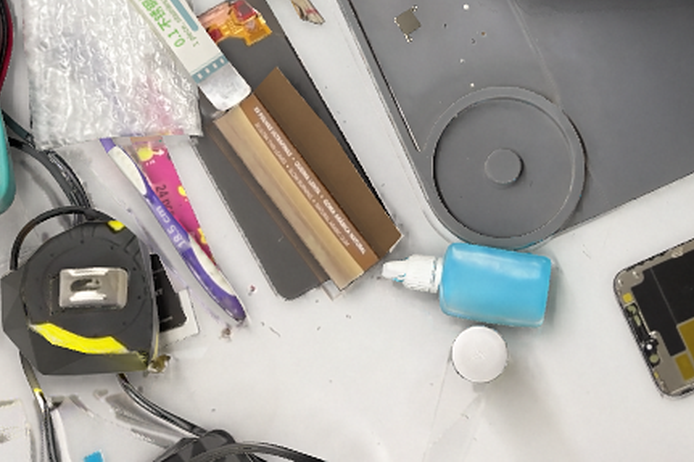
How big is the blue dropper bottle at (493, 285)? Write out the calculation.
Real size ≈ 5.5 cm
Opposite edges: (439, 277), (547, 294)
Apparent size = √((547 - 439)² + (294 - 277)²) = 109 px
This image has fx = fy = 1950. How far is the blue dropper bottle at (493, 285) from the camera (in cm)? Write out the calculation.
Distance from the camera = focal length · real size / apparent size = 1950 · 5.5 / 109 = 98.4 cm
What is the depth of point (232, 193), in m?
1.03
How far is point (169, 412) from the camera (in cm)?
100.3
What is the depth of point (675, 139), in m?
1.02
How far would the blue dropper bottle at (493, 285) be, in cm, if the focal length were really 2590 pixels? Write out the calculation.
Distance from the camera = focal length · real size / apparent size = 2590 · 5.5 / 109 = 130.7 cm
